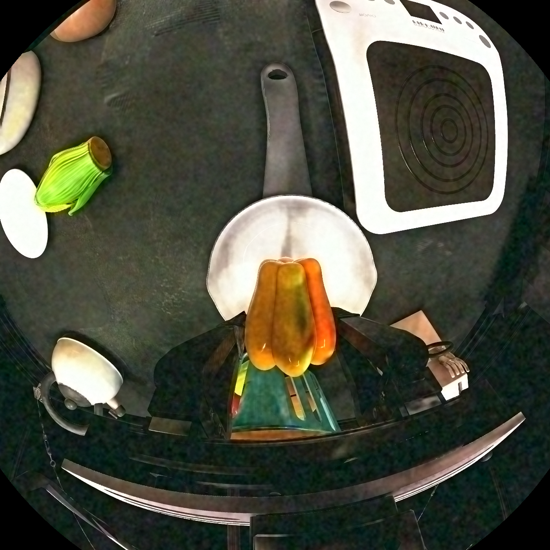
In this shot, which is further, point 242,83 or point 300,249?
point 300,249

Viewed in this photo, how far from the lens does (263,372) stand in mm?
203

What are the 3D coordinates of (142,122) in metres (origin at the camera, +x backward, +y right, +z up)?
(-0.120, -0.093, 0.107)

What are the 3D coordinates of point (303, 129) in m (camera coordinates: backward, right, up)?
(-0.134, 0.019, 0.098)

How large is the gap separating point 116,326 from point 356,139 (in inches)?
11.70

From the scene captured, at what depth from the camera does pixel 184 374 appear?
6.8 cm

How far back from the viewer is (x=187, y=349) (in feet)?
0.276

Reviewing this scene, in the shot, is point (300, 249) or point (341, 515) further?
point (300, 249)

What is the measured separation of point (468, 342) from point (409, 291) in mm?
236

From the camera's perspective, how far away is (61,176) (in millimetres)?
95

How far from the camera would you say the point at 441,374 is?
0.161 meters

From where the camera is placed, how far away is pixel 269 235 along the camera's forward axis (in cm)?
17.4

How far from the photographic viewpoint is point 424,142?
10.7 centimetres

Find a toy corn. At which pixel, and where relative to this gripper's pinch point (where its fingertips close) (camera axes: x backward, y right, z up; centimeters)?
(79, 171), offset (3.7, -13.3, 9.4)

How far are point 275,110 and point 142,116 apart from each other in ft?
0.311

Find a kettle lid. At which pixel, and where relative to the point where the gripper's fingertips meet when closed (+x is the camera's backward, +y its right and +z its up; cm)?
[72, 398], offset (-5.8, -28.1, -14.0)

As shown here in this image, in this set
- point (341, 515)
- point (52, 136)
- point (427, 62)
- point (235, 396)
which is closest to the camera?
point (341, 515)

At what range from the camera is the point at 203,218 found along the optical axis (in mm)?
166

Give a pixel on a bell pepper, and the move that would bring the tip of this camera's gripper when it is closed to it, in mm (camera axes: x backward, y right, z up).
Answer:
[285,338], offset (38, -2, -1)

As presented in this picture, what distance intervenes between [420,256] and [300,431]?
0.186 m
